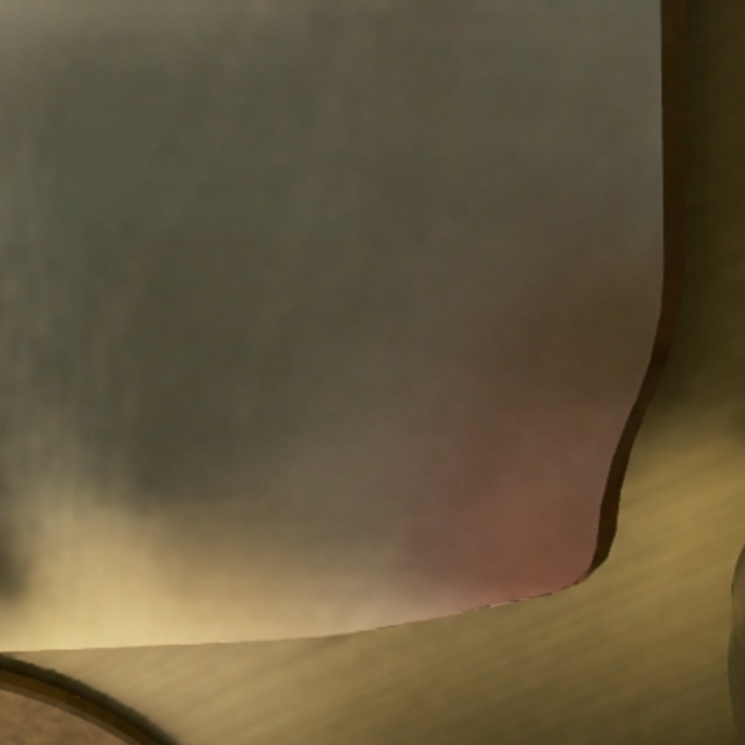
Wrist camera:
- How much reach is still needed along the approach axis to get level with the spot at pixel (191,249) (centimeters)? Tell me briefly.
- Estimated 0.9 centimeters.
- Is the spot at pixel (191,249) positioned to the left or right of the gripper in this frame? Tell me briefly.
- left
- Determine how far the end effector tips are from the spot at pixel (462,300). I need it in centimeters. Tell me briefly.
- 3.4 centimeters, roughly.
- On which side, left or right, of the fingers is the spot at pixel (116,89)? Tell me briefly.
- I'd say left.
- Along the viewing direction, how far away is the spot at pixel (116,89) (centimeters)? Tell me briefly.
- 8.7 centimeters or so.
